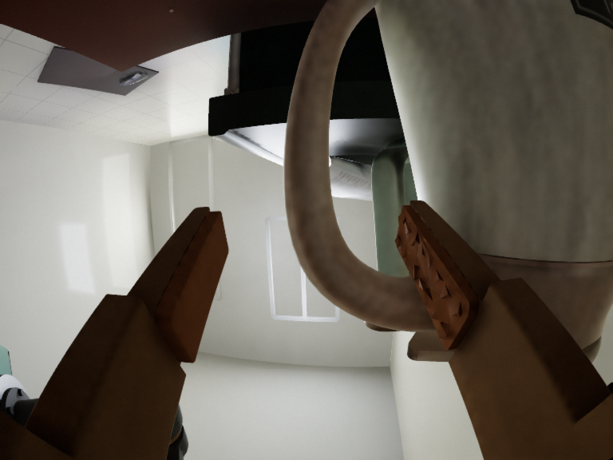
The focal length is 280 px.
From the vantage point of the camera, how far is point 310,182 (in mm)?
91

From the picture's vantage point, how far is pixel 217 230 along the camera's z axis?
0.061 meters

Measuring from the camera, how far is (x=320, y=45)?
86mm

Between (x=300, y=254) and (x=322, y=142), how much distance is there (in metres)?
0.039

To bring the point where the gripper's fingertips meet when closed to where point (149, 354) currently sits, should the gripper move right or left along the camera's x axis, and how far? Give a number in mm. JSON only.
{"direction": "left", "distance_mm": 24}

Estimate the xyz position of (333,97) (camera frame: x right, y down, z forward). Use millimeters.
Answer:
(24, -116, 224)

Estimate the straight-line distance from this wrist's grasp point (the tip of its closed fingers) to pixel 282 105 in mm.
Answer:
199

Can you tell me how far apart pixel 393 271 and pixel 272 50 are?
0.265 metres

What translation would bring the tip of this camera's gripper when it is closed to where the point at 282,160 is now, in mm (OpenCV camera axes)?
(-43, -120, 401)

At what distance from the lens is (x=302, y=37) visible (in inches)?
9.94

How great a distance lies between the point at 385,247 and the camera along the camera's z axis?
0.812 feet

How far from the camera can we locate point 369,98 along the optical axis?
0.219m

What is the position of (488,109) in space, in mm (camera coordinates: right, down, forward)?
(56, -37, 67)

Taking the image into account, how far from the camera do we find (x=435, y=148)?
9.2 cm

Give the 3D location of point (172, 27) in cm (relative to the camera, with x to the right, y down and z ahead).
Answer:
(-11.8, -17.8, 17.7)

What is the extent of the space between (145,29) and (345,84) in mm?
189

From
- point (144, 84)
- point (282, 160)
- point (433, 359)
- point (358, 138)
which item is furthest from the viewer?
point (144, 84)

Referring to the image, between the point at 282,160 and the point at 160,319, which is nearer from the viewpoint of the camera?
the point at 160,319

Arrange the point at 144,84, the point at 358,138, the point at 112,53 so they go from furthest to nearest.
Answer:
the point at 144,84
the point at 358,138
the point at 112,53

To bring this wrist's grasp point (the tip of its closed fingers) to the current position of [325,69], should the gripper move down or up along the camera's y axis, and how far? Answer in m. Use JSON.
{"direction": "up", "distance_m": 0.057}

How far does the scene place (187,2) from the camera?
0.149m

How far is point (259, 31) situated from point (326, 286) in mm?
304

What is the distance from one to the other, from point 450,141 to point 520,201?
3.2cm

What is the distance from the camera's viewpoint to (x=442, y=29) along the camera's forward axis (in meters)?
0.070

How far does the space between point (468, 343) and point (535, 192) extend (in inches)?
2.25

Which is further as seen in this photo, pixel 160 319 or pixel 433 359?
pixel 433 359
